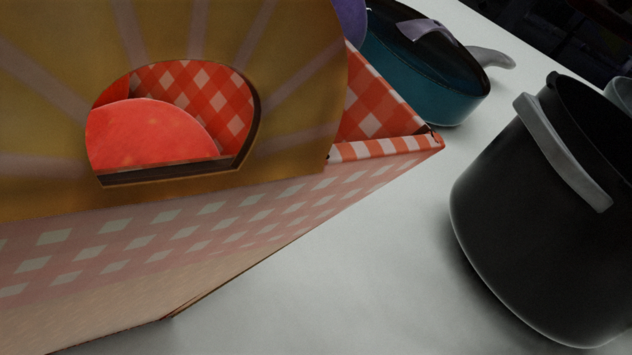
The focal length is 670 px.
Operator: Find the real distance, not the image one, between the point at (203, 237) and the point at (223, 141).
Robot: Roughly 0.062 m.
Operator: Estimate the camera's range to the point at (566, 267).
Robot: Roughly 0.280 m.
Operator: Tell me if the point at (219, 223) is beyond 0.1 m from the camera.
Robot: Yes.
Operator: Guess how far the point at (495, 203) is from the lens.
Robot: Roughly 0.299 m.
Operator: please estimate depth for the point at (506, 146)
Robot: Roughly 0.306 m.
Operator: Tell me the distance from the camera to the point at (203, 237).
Robot: Roughly 0.148 m.
Operator: Where along the depth axis is the point at (223, 141), counting from the camera?
Robot: Roughly 0.205 m.
